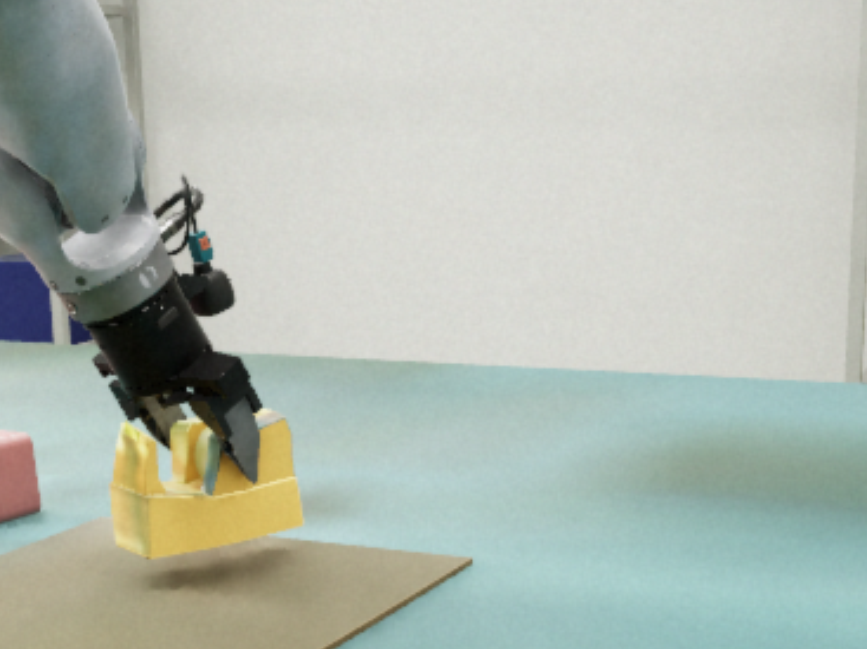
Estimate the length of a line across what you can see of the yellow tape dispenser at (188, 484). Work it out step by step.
Physical span ≈ 13.2 cm
Edges: (111, 492), (294, 475)
Span in pixels = √((294 − 111)² + (492 − 475)²) = 184 px
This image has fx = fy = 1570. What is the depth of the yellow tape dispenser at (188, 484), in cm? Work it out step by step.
Depth = focal length × physical span ÷ span in pixels = 1570 × 13.2 ÷ 184 = 112.6 cm
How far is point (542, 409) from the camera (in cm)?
174.5
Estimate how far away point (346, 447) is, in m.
1.56
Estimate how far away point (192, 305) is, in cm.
107.6
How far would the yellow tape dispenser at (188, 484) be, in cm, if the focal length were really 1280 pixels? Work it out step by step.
Depth = focal length × physical span ÷ span in pixels = 1280 × 13.2 ÷ 184 = 91.8 cm
